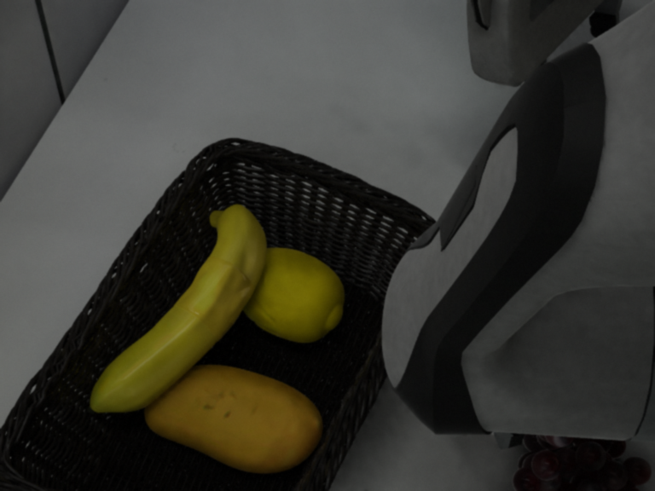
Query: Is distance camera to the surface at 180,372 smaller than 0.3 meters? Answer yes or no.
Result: No
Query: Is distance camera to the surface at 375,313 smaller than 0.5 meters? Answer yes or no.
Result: No
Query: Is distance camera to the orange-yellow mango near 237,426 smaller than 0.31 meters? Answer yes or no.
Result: No
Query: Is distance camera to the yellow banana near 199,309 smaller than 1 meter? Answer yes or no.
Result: Yes
